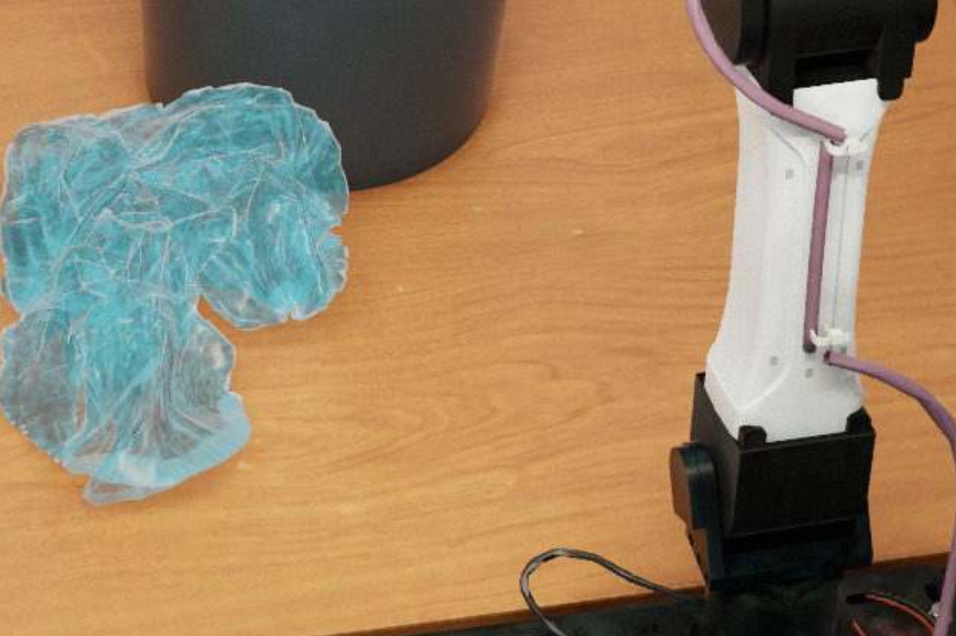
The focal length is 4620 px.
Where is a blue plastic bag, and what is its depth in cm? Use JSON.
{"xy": [139, 421], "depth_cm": 226.2}
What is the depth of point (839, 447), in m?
2.127
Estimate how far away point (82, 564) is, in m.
2.259
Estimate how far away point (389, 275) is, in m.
2.415
